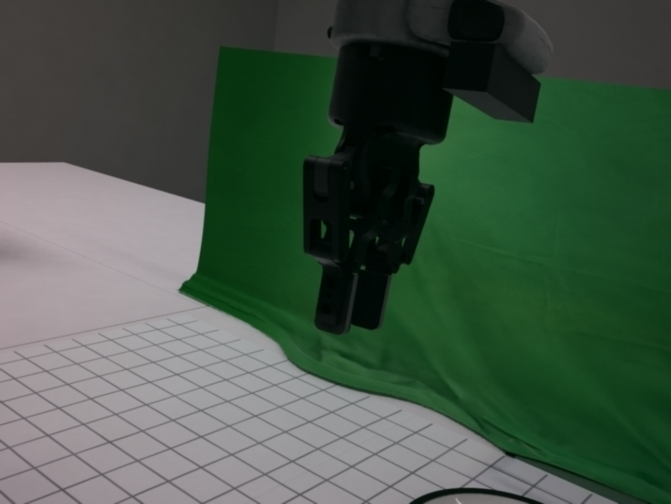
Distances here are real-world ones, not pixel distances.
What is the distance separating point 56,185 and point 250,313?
1.15m

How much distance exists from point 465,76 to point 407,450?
0.50 meters

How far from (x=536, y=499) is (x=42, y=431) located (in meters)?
0.49

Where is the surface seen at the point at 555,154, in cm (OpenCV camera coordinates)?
(24.8, -11.0, 82.5)

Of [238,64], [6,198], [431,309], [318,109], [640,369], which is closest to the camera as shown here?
[640,369]

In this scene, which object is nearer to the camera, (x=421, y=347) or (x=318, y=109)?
(x=421, y=347)

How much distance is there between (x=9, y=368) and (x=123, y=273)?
1.471ft

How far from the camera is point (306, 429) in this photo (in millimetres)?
801

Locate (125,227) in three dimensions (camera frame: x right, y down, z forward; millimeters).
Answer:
(-471, -56, 1641)

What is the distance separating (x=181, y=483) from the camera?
667 mm

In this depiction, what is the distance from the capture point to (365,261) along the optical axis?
487mm

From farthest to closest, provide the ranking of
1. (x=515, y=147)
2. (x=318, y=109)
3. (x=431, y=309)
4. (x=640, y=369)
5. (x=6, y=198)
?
(x=6, y=198), (x=318, y=109), (x=431, y=309), (x=515, y=147), (x=640, y=369)

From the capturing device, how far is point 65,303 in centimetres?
110.3

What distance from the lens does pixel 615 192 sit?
2.584 ft

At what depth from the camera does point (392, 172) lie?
1.423 ft

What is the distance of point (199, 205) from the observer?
78.80 inches

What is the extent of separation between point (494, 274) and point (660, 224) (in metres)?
0.20

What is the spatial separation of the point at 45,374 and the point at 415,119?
61.8 cm

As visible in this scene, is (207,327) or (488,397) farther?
(207,327)

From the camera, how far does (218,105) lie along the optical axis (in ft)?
3.88

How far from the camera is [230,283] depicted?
1193 mm

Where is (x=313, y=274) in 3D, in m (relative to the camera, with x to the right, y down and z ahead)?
(-0.032, 0.034, 1.077)

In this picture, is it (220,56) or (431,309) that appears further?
(220,56)
